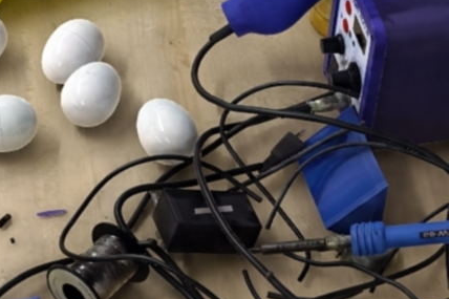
[request] For the white egg at pixel <93, 97>, is its width over 0.5ft? Format: JSON
[reply] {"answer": false}
